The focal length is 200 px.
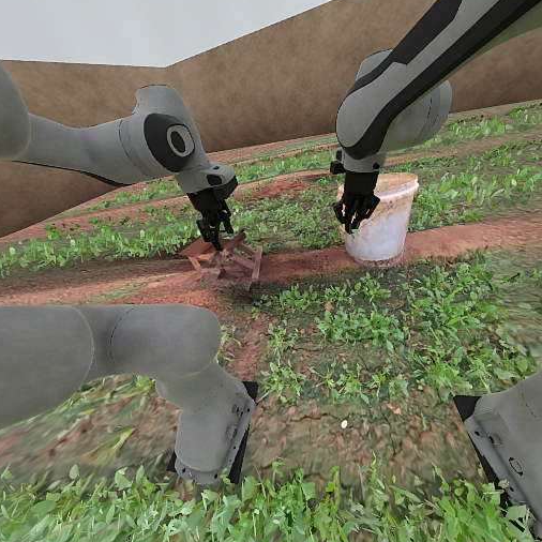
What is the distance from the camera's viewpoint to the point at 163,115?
0.364 metres

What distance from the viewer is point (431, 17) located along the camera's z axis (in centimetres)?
19.0

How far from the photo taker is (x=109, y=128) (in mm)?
358

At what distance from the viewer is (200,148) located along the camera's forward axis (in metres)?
0.458

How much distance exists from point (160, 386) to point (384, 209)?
2.424 feet

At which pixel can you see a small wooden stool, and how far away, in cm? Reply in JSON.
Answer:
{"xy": [202, 249], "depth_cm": 90.0}

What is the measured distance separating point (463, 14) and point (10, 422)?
0.527 meters

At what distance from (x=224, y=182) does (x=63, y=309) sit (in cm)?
35.1

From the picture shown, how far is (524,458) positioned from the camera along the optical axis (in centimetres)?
27.9

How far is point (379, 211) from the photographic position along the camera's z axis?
63.4 cm

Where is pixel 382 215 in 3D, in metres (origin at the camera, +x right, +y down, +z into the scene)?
(0.384, -0.179, 0.638)

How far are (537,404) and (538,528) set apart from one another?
7.87 inches

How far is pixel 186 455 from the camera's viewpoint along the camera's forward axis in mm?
423

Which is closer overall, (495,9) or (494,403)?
(495,9)

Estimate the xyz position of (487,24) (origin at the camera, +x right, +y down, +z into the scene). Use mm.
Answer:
(185, -207, 160)

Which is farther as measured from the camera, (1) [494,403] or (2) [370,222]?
(2) [370,222]

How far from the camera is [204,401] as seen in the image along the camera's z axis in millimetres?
412
